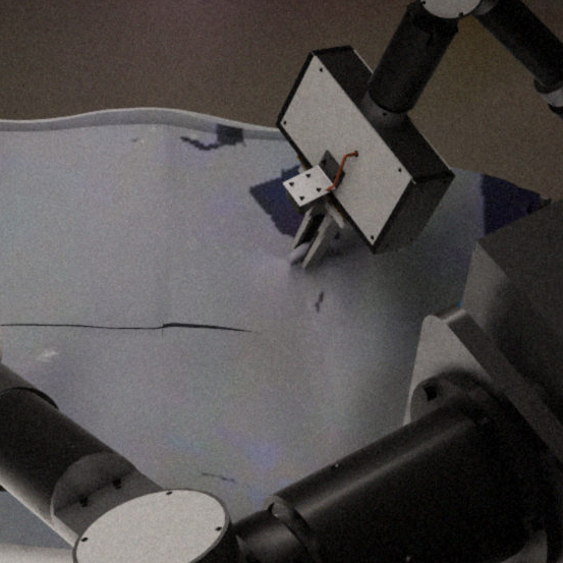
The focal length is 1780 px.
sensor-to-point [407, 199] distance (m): 1.38
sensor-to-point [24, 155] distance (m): 1.57
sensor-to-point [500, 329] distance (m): 1.03
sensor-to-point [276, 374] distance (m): 1.49
